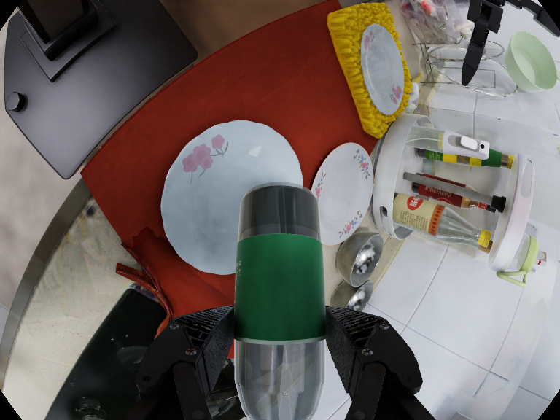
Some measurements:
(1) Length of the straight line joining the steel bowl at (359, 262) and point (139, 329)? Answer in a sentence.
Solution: Going straight from the steel bowl at (359, 262) to point (139, 329) covers 418 millimetres.
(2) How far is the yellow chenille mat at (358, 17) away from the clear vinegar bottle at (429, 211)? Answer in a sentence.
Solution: The distance from the yellow chenille mat at (358, 17) to the clear vinegar bottle at (429, 211) is 361 millimetres.
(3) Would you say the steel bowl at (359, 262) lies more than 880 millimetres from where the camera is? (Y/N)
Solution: N
